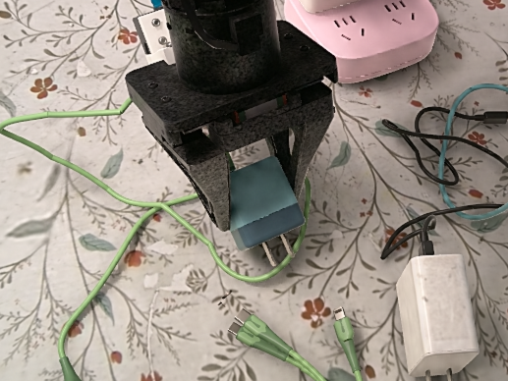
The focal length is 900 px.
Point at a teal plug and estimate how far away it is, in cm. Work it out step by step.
Position in the image: (254, 214)
Edge pixels: (262, 159), (270, 262)
Size in the image = sqrt((270 - 262)^2 + (262 - 159)^2) = 103 px
Physical size ≈ 6.3 cm
Distance = focal length * physical size / size in the image = 900 * 6.3 / 103 = 55.0 cm
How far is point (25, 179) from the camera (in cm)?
58.0
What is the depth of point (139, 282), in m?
0.546
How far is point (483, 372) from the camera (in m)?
0.536
